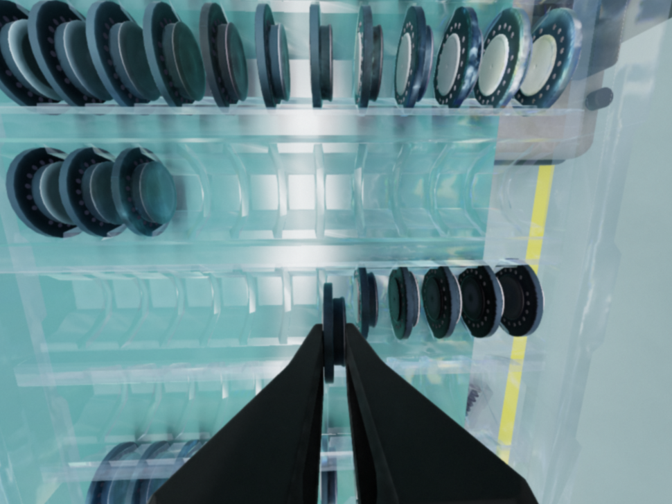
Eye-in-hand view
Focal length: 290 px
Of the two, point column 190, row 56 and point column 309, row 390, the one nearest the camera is point column 309, row 390.
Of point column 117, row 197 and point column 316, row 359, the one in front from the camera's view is point column 316, row 359.
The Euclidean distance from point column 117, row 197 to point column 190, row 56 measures 6.6 centimetres.
